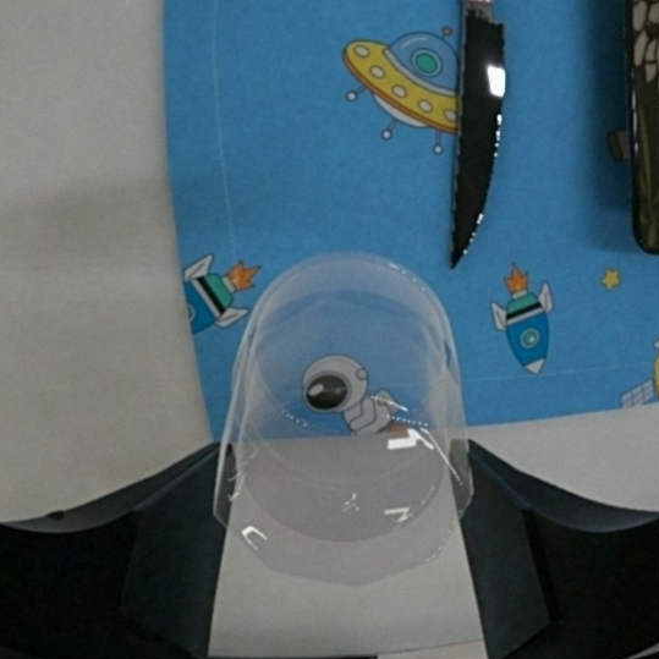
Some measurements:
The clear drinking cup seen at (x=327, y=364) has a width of 6.1 cm.
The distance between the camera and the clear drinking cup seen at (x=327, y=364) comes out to 10.8 cm.
